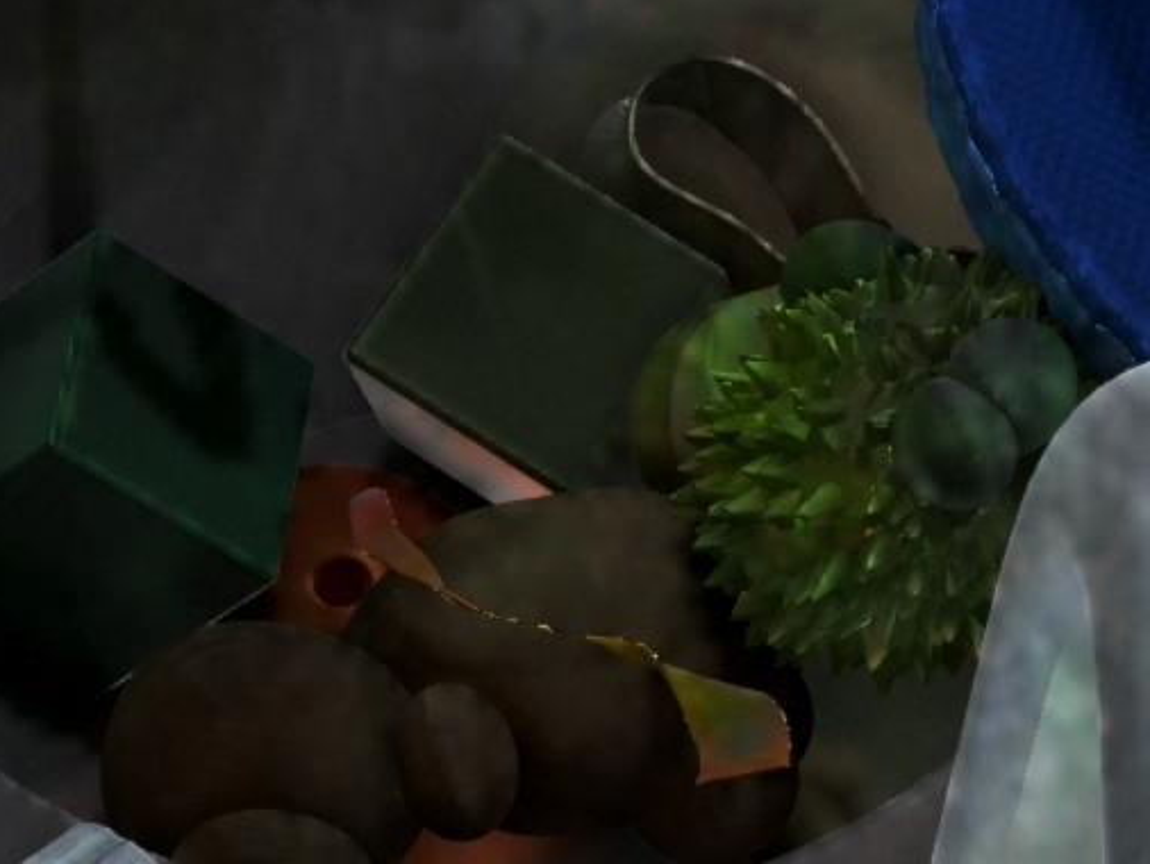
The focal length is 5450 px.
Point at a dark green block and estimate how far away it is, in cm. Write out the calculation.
Location: (67, 474)
Opposite edges: (8, 634), (204, 295)
Span in pixels = sqrt((204 - 8)^2 + (634 - 295)^2) = 392 px
True span ≈ 4.0 cm
Depth = focal length * true span / span in pixels = 5450 * 4.0 / 392 = 55.6 cm
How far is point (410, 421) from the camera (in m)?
0.575
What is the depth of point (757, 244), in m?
0.573
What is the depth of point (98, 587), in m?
0.552
